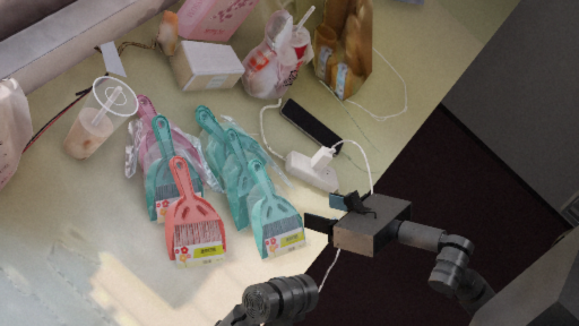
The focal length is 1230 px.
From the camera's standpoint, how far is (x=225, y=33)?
273.9 cm

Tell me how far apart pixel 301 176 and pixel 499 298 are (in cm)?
67.2

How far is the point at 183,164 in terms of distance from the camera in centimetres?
229.2

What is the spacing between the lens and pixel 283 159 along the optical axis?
2.588 m

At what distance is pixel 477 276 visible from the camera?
2199 millimetres

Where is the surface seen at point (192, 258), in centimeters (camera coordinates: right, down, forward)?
(-17.6, 17.4, 224.0)

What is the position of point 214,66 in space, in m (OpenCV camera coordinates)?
(-0.157, -0.202, 2.570)

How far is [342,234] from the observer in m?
2.221

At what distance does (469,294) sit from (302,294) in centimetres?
67.0

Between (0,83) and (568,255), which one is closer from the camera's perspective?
(568,255)

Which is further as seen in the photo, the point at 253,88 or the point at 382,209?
the point at 253,88

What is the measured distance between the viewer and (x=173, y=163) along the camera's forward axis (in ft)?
7.476

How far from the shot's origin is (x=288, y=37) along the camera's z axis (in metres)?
2.666

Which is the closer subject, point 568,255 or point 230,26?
point 568,255

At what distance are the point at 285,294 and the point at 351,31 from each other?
5.239 feet

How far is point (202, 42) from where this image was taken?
2.602 meters

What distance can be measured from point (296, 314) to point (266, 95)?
1.135 m

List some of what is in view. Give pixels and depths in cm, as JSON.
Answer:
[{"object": "paper label card", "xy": [205, 254], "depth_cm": 226.5}, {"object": "coral red dustpan", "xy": [167, 221], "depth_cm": 223.3}, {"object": "brown bag", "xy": [339, 29], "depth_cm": 303.3}, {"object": "white plastic bag", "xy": [279, 68], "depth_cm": 268.6}, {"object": "coral red brush", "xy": [187, 203], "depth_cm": 226.4}]
